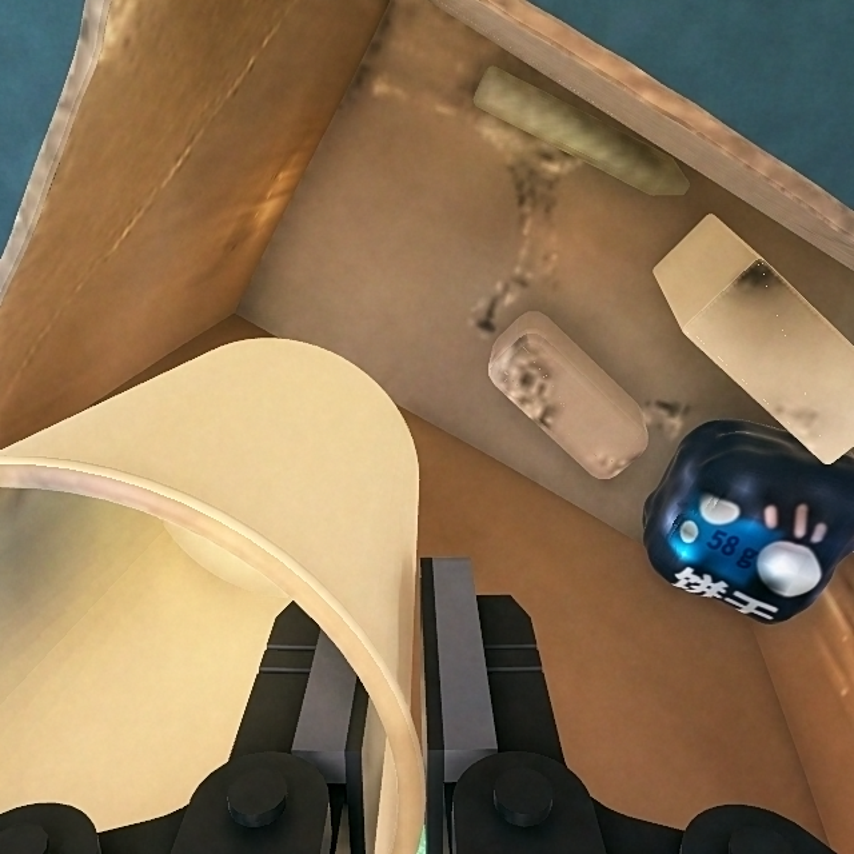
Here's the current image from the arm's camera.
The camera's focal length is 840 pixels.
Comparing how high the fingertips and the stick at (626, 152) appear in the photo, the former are lower.
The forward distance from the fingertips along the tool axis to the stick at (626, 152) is 18 cm.
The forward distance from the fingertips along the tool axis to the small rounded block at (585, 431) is 16 cm.
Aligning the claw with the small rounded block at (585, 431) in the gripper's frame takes 5 cm right and 4 cm down.
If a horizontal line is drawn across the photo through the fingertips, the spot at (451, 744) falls below it.
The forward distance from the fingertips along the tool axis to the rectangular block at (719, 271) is 13 cm.
